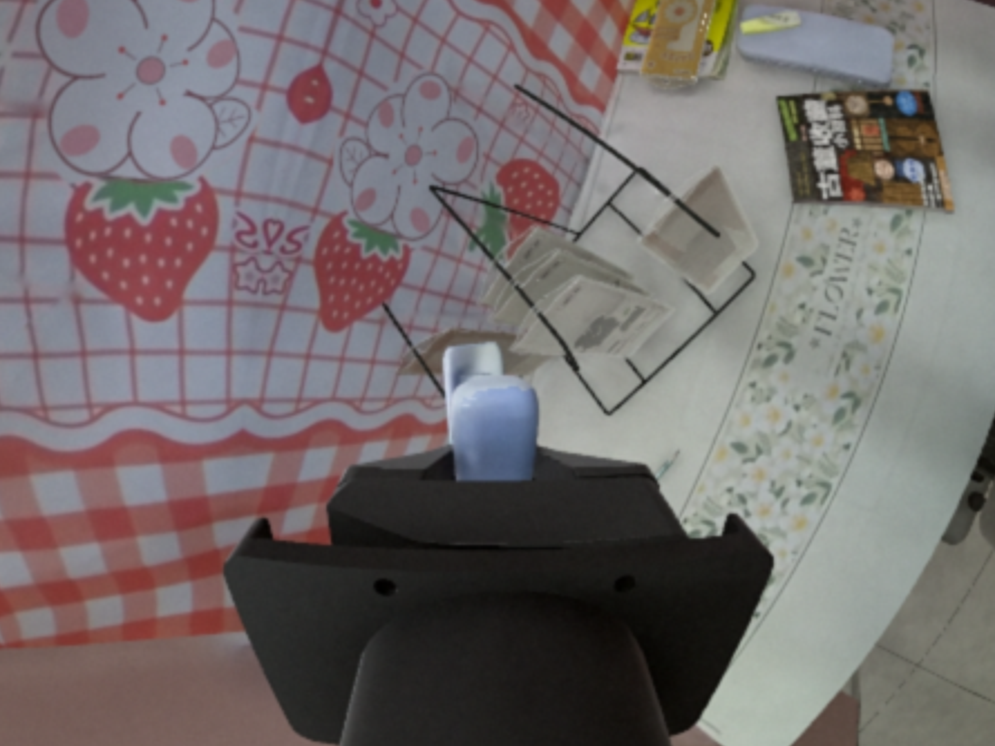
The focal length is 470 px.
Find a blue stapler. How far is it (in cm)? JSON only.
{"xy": [475, 405], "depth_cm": 13.0}
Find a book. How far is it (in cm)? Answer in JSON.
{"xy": [861, 132], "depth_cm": 35.8}
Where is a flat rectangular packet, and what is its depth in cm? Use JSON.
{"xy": [707, 202], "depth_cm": 29.6}
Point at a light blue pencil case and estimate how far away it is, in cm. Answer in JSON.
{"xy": [850, 48], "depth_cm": 33.4}
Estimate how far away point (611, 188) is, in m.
0.589
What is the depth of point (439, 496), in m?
0.092
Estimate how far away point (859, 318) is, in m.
0.392
